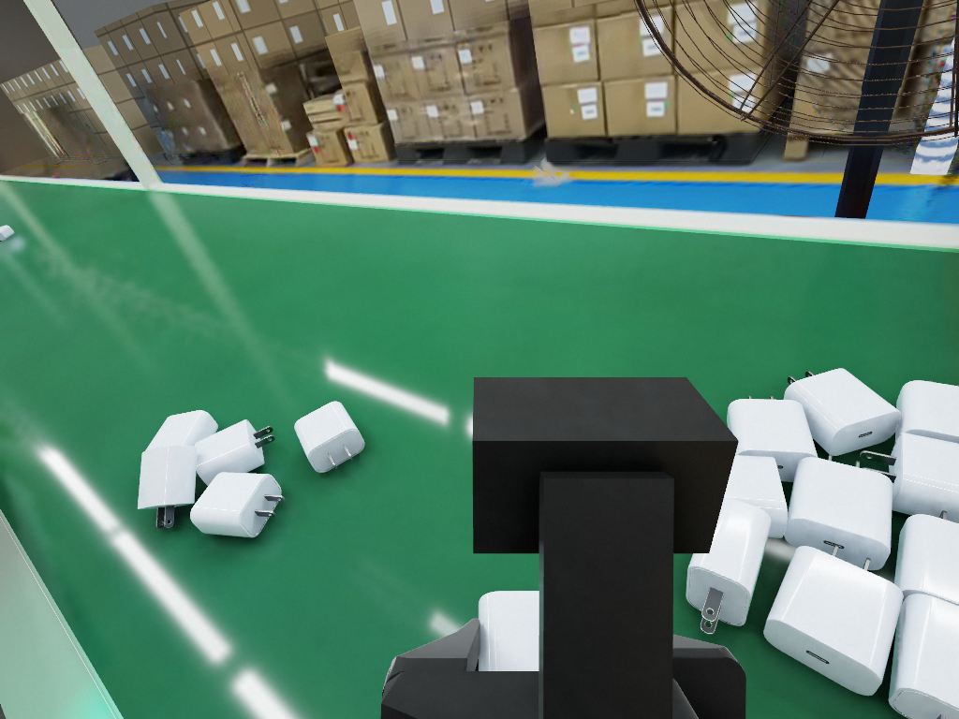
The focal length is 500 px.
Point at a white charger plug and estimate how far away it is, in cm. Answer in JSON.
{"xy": [845, 616], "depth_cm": 21.1}
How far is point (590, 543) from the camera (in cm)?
7.7
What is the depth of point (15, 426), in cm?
54.4
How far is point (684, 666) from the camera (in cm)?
12.1
